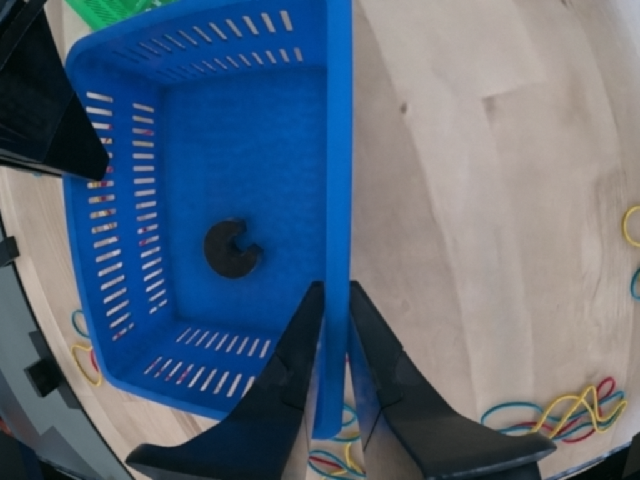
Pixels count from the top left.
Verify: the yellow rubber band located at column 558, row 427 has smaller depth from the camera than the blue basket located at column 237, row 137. No
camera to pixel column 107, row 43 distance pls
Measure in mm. About 90mm
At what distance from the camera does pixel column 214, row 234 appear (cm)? About 14cm
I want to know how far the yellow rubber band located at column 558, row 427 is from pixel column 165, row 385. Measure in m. About 0.28m
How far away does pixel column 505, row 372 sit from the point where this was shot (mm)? About 194mm
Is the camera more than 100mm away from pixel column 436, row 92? Yes
